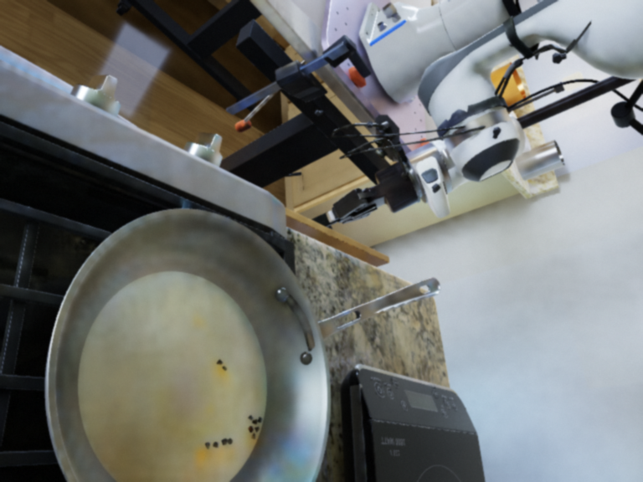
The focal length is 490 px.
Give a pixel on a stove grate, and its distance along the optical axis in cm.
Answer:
(22,295), 33.1 cm

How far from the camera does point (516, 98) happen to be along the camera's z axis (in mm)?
1998

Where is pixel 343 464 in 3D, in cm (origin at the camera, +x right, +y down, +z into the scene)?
(2.6, 26.5, 58.3)

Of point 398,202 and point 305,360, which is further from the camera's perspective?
point 398,202

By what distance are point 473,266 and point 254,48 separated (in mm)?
1535

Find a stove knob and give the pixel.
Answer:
(209, 146)

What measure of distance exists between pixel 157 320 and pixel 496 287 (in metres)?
1.825

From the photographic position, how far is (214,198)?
0.521 metres

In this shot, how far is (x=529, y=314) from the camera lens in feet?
6.254

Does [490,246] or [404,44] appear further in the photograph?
[490,246]

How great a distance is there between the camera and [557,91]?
1.933 meters

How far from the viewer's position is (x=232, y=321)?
47.0 cm

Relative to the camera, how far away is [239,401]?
448mm

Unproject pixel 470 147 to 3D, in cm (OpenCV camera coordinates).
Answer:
(20.7, -12.9, 68.2)

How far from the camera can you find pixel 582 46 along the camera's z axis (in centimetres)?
55.5

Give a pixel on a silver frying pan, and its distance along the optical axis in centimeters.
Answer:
[172, 399], 39.4 centimeters

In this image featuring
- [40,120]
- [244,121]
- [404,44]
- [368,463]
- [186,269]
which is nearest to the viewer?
[40,120]

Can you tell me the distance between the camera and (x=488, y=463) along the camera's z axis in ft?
6.075

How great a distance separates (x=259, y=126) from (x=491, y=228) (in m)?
1.113

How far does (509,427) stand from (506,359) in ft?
0.811
